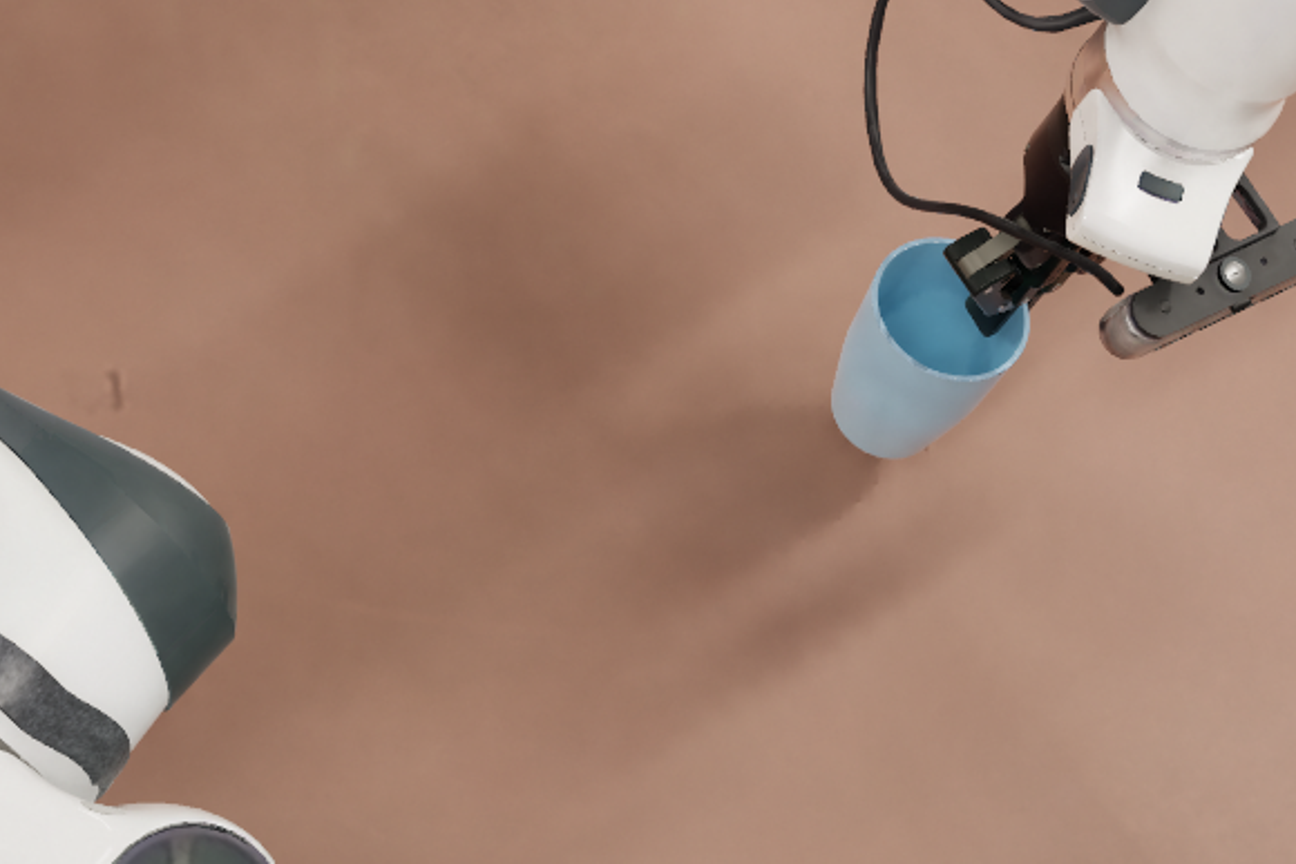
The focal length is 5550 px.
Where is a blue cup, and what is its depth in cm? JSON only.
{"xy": [923, 349], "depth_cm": 271.1}
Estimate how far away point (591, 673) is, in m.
2.632
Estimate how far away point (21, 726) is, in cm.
180.9
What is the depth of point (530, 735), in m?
2.606
